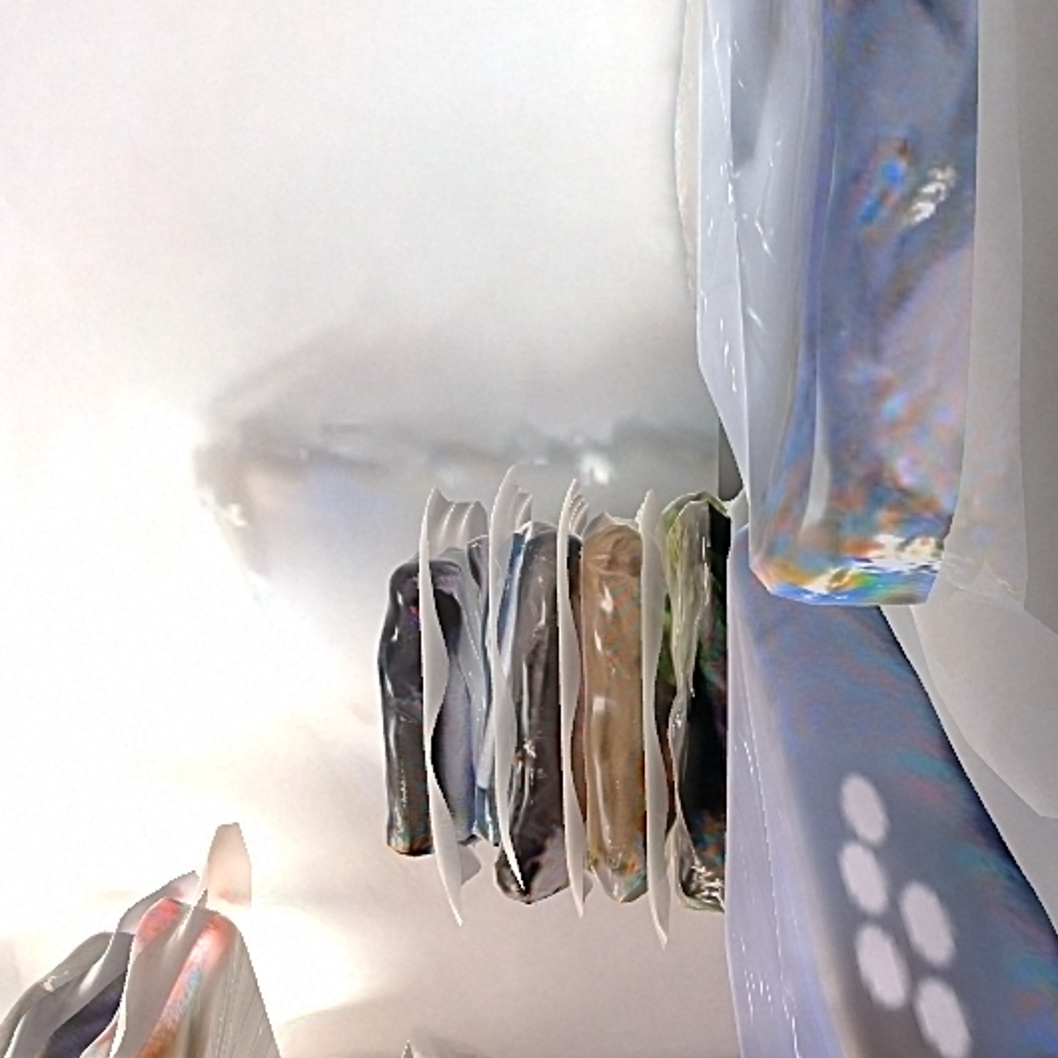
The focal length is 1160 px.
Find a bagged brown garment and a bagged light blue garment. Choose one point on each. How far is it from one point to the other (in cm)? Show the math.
Bagged brown garment: pixel (633, 561), depth ≈ 51.9 cm
Bagged light blue garment: pixel (496, 575), depth ≈ 52.2 cm
Difference in the image plane ≈ 6.3 cm
Depth difference = 52.2 − 51.9 = 0.3 cm
Straight-line distance = √(difference in the image plane² + depth difference²) = √(6.3² + 0.3²) = 6.3 cm
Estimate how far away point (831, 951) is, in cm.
15.3
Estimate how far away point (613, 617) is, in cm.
51.8
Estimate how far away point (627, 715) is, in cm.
52.3
